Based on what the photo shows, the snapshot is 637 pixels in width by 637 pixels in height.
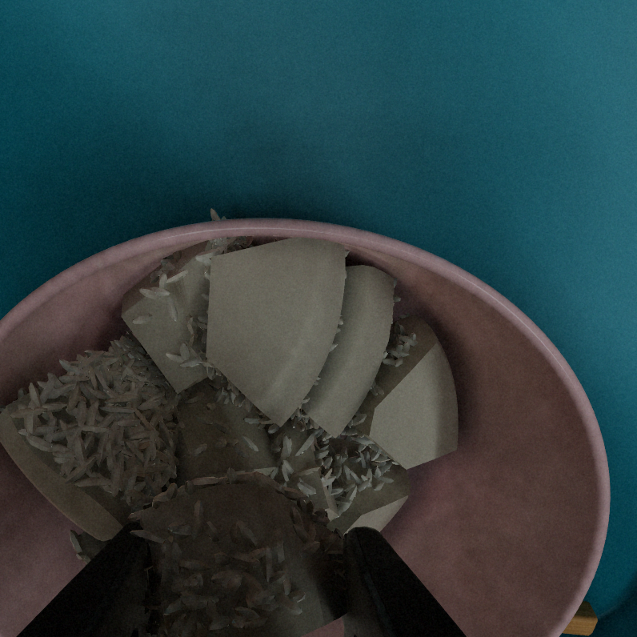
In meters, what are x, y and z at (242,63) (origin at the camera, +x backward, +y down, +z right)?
(-0.119, -0.053, -0.016)

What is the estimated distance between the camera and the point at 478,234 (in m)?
0.137

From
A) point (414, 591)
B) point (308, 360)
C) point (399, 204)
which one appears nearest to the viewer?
point (414, 591)

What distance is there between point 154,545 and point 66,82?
9.3 centimetres

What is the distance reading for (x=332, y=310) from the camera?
0.376ft

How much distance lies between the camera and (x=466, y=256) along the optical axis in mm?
139

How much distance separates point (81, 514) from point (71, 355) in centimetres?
3.6

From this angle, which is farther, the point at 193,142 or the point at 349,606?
the point at 193,142

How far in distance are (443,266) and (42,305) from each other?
0.060 meters

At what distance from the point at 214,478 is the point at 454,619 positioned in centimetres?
7.5

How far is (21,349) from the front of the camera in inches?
3.90

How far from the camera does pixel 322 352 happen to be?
11.4cm

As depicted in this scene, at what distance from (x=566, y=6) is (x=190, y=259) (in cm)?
8.9

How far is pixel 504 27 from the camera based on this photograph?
0.120 m

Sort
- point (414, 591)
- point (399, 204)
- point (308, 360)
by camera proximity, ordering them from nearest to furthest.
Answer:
point (414, 591), point (308, 360), point (399, 204)

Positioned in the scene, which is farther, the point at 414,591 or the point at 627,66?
the point at 627,66

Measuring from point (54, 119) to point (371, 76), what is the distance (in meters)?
0.068

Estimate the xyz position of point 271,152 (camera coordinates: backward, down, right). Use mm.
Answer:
(-127, -36, -10)

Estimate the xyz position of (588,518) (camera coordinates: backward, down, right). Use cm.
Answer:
(-11.0, 3.5, 4.7)

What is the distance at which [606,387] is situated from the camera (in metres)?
0.156

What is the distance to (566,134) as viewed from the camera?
129 millimetres

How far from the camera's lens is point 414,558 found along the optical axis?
15.1 cm
